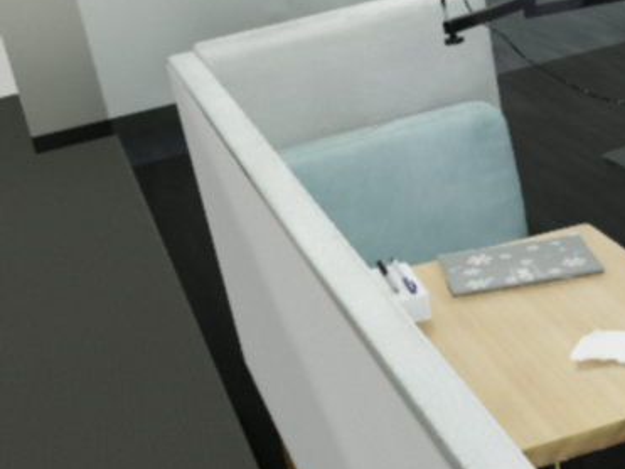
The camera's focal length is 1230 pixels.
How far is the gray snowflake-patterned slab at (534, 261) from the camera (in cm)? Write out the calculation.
True size ≈ 26.4 cm
Edges: (445, 276), (592, 252)
Apparent size = √((592 - 445)² + (276 - 252)²) = 149 px
Depth = focal length · true size / apparent size = 1230 · 26.4 / 149 = 217.9 cm
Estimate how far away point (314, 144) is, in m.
2.632
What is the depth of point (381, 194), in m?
2.664
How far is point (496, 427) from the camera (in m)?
1.099
